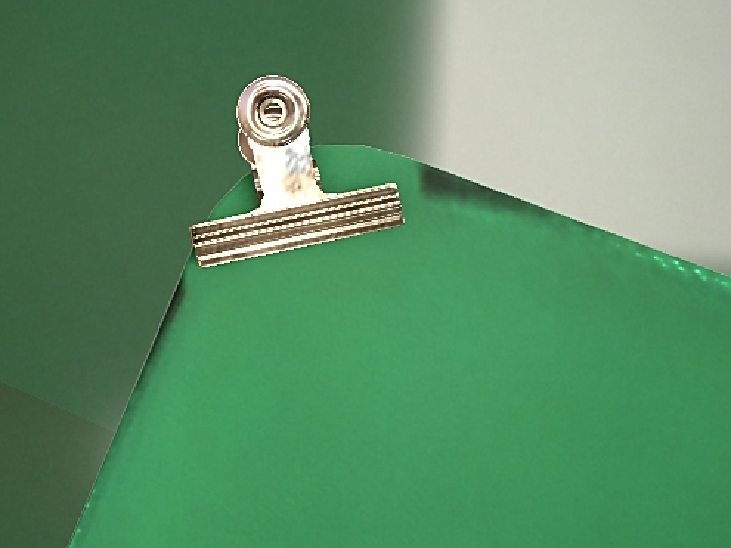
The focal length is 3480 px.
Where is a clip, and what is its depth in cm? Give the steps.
Position in the image: (284, 217)
Edges: (265, 77), (301, 247)
Span in the image = √((301 - 265)² + (247 - 77)²) = 174 px
Actual span ≈ 6.3 cm
Distance from the camera = focal length · actual span / span in the image = 3480 · 6.3 / 174 = 126.0 cm
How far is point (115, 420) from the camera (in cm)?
206.5
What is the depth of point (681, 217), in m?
2.090
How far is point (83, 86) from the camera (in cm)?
211.9
